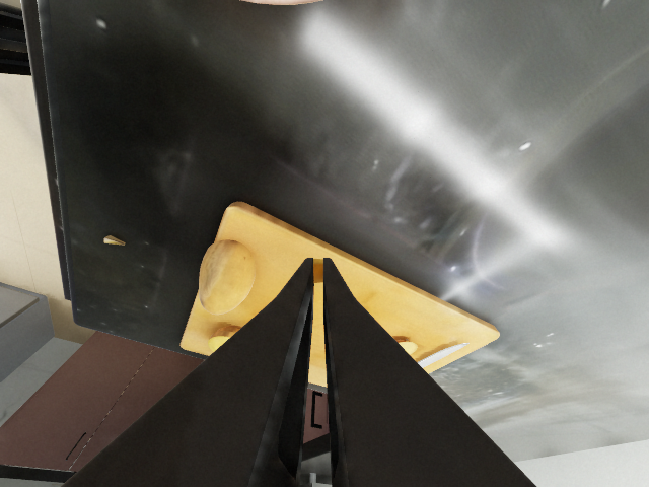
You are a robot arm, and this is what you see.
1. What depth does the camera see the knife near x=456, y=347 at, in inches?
9.7 inches
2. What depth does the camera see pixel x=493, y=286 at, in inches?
8.3 inches
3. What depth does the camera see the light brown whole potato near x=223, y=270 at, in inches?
6.2 inches
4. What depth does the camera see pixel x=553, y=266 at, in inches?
7.7 inches
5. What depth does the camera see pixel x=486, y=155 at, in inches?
5.5 inches
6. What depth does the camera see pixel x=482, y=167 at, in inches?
5.7 inches
